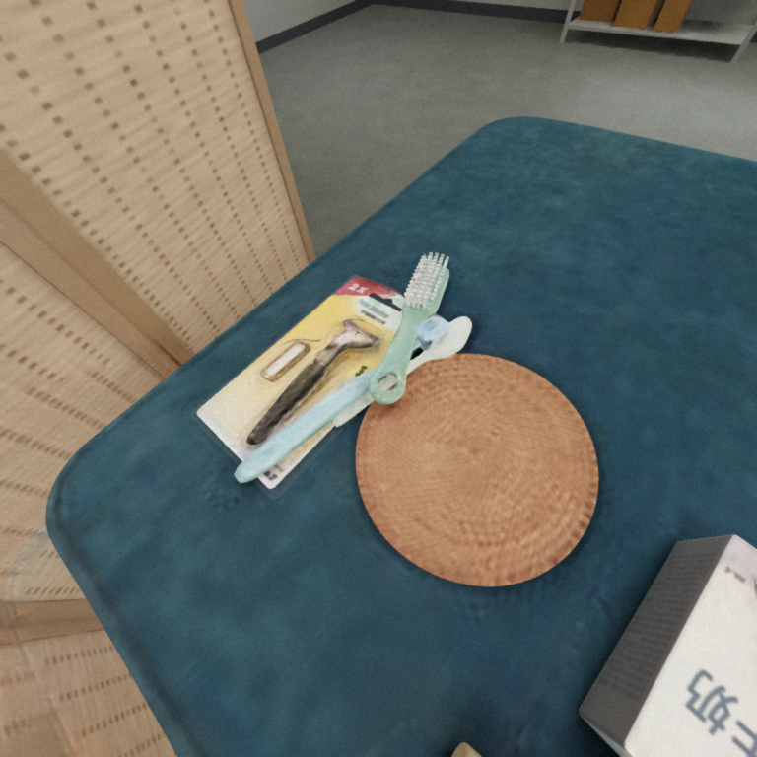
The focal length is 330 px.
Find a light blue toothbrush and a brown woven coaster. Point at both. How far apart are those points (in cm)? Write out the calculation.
Light blue toothbrush: pixel (281, 447), depth ≈ 21.8 cm
Brown woven coaster: pixel (491, 444), depth ≈ 22.3 cm
Difference across the image ≈ 14.0 cm
Depth difference = 22.3 - 21.8 = 0.5 cm
Straight-line distance = √(difference across the image² + depth difference²) = √(14.0² + 0.5²) = 14.0 cm
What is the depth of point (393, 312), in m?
0.29
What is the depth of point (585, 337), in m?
0.27
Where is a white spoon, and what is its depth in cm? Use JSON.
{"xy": [450, 346], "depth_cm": 26.9}
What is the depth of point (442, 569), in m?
0.19
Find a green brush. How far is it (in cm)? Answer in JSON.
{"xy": [403, 342], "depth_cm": 25.4}
